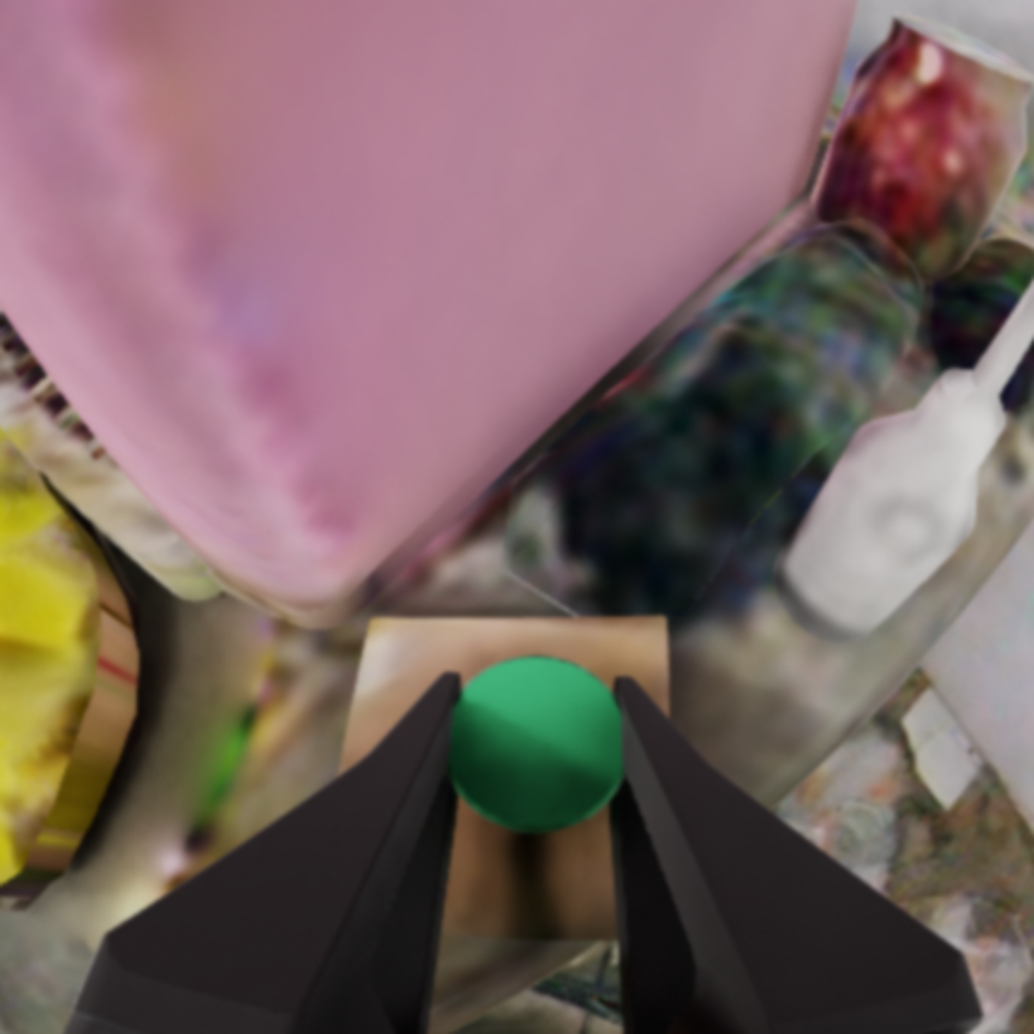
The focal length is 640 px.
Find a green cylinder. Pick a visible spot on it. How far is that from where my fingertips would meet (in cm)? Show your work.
Where the fingertips would meet: at (536, 701), depth ≈ 11.0 cm
Green cylinder: at (524, 754), depth ≈ 9.3 cm
Ahead = object depth - fingertip depth = 9.3 - 11.0 = -1.7 cm
Right of the fingertips ≈ -0.3 cm
Down from the fingertips ≈ 0.4 cm
Distance = √(ahead² + right² + down²) = √((-1.7)² + (-0.3)² + 0.4²) = 1.8 cm
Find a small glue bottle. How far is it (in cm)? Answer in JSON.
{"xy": [860, 574], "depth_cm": 11.8}
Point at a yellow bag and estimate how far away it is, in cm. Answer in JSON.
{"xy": [46, 663], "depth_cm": 11.6}
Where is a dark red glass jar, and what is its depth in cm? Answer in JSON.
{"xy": [908, 140], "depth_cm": 16.7}
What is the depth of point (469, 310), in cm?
11.1
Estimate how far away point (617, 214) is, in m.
0.13
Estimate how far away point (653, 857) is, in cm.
8.8
